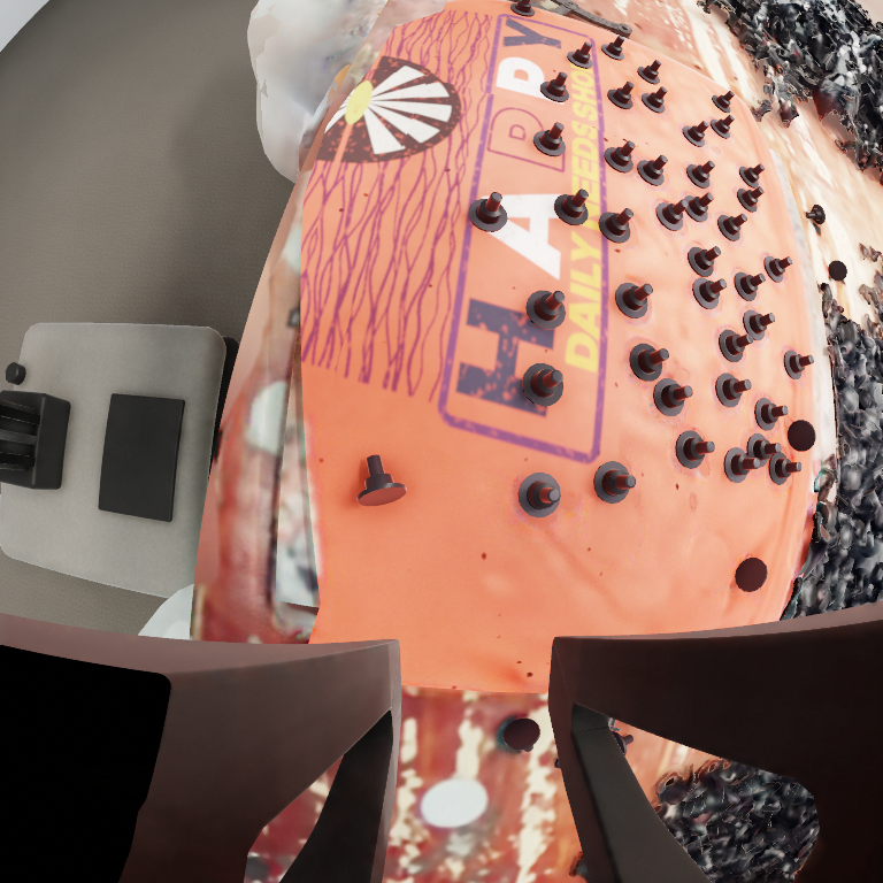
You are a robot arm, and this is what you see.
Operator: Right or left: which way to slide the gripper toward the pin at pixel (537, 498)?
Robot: Confirmed: right.
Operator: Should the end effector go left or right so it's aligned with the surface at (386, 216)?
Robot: It's left for the surface at (386, 216).
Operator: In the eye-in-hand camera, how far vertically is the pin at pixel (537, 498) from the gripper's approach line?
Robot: Roughly 0.025 m up.
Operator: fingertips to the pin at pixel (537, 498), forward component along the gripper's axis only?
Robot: Approx. 0.062 m.
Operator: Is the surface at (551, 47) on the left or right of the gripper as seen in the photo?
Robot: Looks like right.
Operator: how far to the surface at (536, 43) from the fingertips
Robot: Around 0.263 m to the surface at (536, 43).
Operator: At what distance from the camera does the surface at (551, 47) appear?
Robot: 0.167 m, roughly.
